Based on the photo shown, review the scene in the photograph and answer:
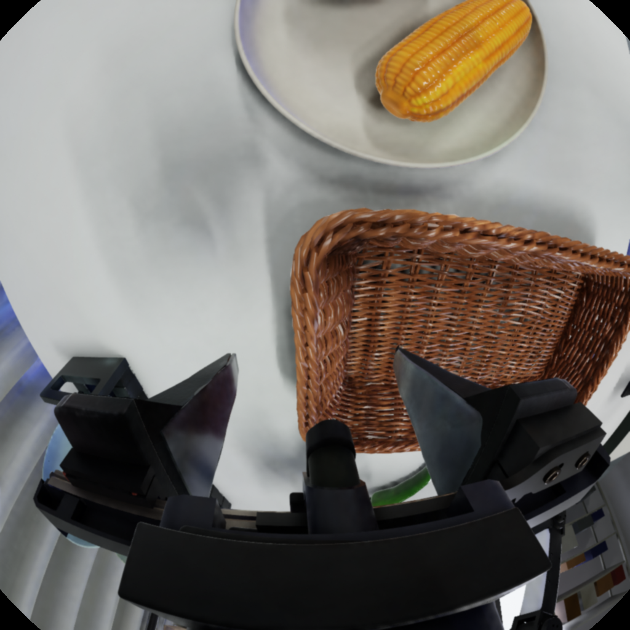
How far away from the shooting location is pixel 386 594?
0.020 m

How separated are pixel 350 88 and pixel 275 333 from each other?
0.193 metres

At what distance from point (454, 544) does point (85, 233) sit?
0.304 metres

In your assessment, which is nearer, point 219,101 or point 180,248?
point 219,101

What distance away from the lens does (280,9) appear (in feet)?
0.343

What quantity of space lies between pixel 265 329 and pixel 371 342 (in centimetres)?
8.8

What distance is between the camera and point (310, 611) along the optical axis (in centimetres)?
1.8

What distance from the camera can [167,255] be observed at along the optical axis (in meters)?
0.208

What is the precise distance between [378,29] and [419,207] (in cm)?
12.6

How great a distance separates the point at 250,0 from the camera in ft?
0.307

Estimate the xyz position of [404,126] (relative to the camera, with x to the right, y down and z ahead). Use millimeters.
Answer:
(55, -116, 145)

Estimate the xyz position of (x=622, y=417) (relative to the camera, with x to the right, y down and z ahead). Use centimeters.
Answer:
(64.9, 21.6, 32.5)

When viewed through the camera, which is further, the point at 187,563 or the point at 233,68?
the point at 233,68

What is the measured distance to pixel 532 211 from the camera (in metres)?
0.167

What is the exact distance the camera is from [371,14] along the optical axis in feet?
0.348

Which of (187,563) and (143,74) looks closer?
(187,563)

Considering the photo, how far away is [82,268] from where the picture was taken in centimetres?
21.7
